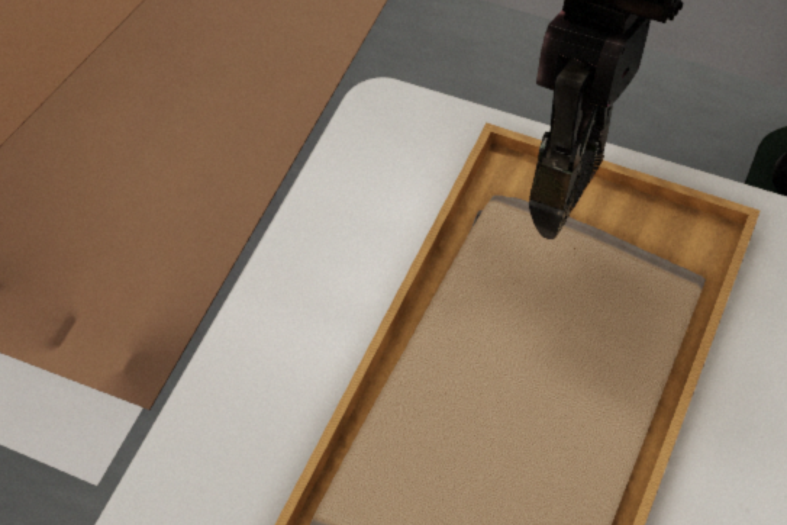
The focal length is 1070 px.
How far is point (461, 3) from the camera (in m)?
2.10
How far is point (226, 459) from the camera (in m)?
0.86
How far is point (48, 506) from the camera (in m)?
1.67
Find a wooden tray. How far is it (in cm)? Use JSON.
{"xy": [699, 200], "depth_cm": 94.0}
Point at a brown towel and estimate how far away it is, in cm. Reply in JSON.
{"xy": [480, 501], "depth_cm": 80.8}
